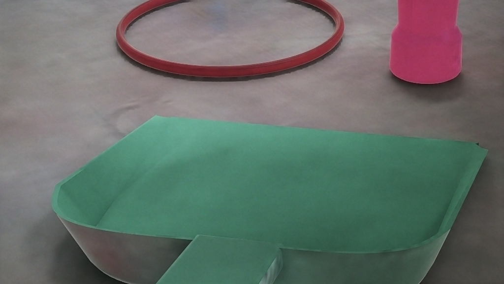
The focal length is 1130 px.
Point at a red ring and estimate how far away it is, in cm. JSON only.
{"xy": [208, 70], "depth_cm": 52.1}
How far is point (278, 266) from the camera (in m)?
0.34
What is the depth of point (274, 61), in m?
0.52
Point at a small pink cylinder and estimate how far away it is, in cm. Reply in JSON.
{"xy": [439, 52], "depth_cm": 50.2}
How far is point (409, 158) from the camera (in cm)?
44.4
